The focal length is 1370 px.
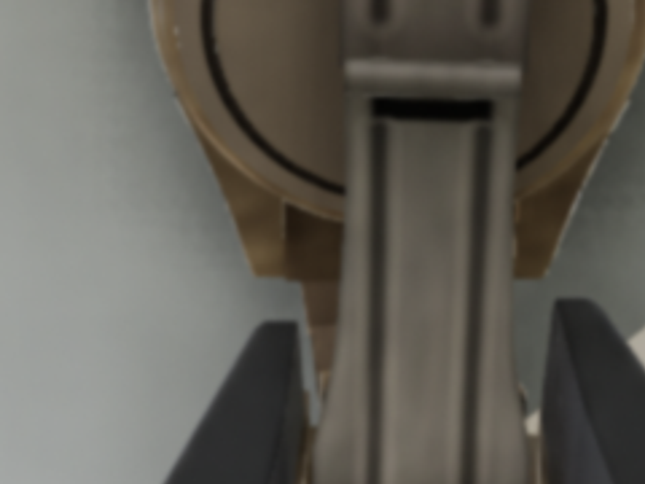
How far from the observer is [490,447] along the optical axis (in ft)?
0.293

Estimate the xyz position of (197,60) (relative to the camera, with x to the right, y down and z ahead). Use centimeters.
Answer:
(-1.0, -1.4, 10.7)

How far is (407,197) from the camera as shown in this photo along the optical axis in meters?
0.084

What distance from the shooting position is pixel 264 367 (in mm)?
99

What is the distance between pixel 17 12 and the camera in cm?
12.9

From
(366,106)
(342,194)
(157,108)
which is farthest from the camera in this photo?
(157,108)

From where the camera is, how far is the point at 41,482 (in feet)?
0.508

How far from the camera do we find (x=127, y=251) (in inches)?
5.54

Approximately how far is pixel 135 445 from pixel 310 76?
6.1cm

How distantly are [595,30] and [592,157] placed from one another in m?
0.013

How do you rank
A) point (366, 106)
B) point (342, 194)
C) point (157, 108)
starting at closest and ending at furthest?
point (366, 106), point (342, 194), point (157, 108)

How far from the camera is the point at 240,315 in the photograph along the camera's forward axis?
14.4 centimetres

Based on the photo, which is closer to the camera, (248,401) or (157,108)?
(248,401)

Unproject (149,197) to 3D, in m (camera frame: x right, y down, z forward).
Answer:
(-0.017, -0.004, 0.138)

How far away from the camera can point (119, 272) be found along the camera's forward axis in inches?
5.59

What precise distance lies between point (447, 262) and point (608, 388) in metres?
0.014

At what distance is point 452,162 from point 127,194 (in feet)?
0.204

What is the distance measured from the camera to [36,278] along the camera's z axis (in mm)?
143

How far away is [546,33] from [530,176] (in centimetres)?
1.3

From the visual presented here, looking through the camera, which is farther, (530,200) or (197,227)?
(197,227)

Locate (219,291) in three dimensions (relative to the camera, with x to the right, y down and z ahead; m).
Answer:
(-0.011, 0.005, 0.143)

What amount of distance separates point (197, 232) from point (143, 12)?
2.3cm
